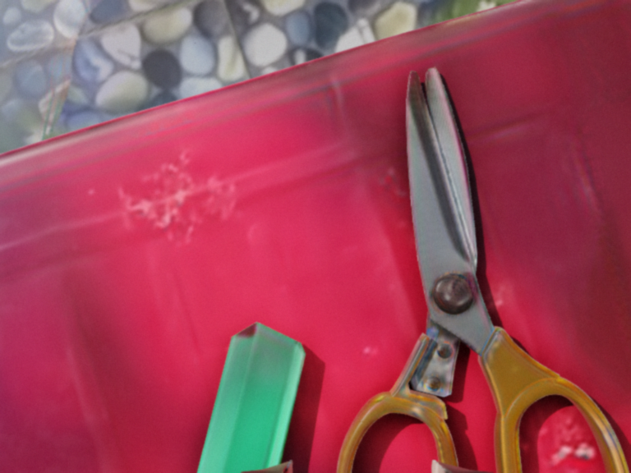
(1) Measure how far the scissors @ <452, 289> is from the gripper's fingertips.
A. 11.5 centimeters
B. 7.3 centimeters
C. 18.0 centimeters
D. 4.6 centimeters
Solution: B.
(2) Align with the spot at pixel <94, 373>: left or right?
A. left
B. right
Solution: A.
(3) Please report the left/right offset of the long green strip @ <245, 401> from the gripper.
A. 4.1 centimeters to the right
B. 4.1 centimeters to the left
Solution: B.
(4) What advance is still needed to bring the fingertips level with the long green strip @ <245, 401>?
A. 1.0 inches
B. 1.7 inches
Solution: B.
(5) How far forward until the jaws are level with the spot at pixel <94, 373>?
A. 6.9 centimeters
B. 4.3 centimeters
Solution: B.
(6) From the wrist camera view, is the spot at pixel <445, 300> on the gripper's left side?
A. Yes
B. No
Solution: B.
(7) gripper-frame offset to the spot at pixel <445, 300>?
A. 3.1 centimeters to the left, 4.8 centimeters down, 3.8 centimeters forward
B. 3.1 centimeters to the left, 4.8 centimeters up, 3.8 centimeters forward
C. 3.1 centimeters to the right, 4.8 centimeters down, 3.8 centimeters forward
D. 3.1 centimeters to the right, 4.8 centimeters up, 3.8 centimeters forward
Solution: D.
